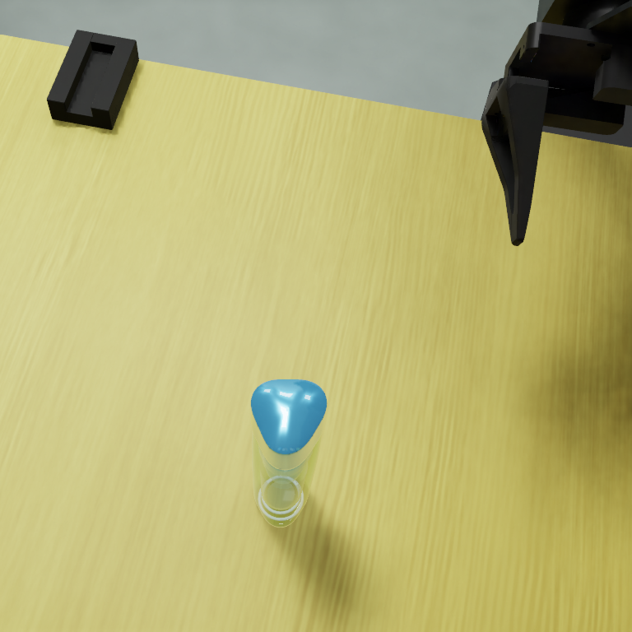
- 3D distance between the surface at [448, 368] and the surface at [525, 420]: 0.061 m
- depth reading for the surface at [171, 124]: 0.755 m
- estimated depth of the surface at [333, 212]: 0.722 m
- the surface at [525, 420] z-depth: 0.647 m
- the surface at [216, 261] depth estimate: 0.696 m
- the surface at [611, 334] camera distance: 0.682 m
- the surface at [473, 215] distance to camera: 0.727 m
